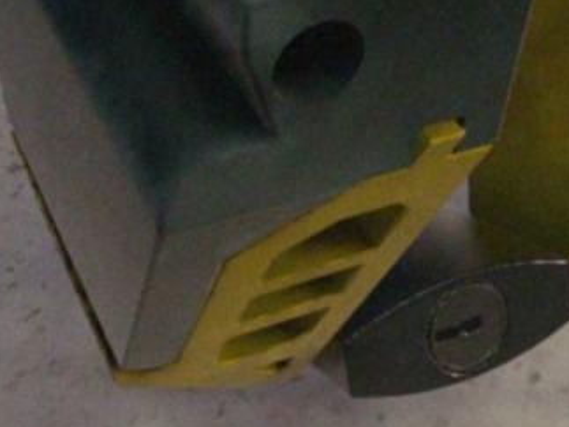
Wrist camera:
> Would you say the surface at <404, 32> is behind the surface at <358, 334>, depth-wise, from the camera's view? Return a boolean.
False
> Report the depth value at the surface at <169, 366>. [cm]
9.4
> Give me the depth of the surface at <59, 2>. [cm]
7.4
> How far from the camera would you say the surface at <286, 62> is? [cm]
6.3
